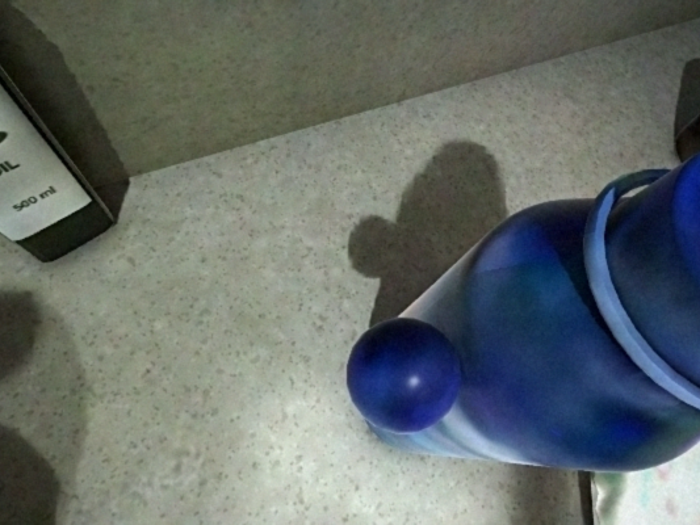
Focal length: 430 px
> Tell me how far into the scene point (325, 327) sits, measured from the camera. I need it in mm. Digits only.
342
> Could you estimate how far point (472, 356) is from the camera (mm)? Digits only.
141
> how far between point (171, 282) and point (662, 145)
I need it in mm. Digits only.
554
> Which is further off, point (198, 158) or point (662, 145)?
point (662, 145)
